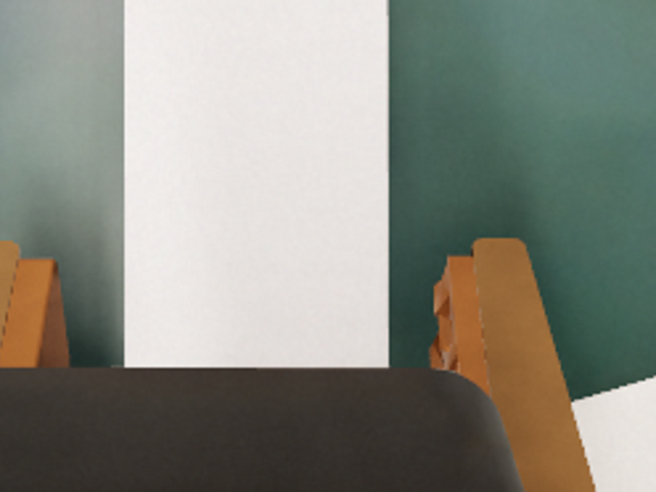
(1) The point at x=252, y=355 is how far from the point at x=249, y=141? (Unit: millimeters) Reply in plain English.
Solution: The distance is about 20 mm.
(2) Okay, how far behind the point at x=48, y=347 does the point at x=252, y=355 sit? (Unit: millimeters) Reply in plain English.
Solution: My estimate is 21 mm.
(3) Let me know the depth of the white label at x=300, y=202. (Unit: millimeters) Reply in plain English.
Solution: Looks like 148 mm.
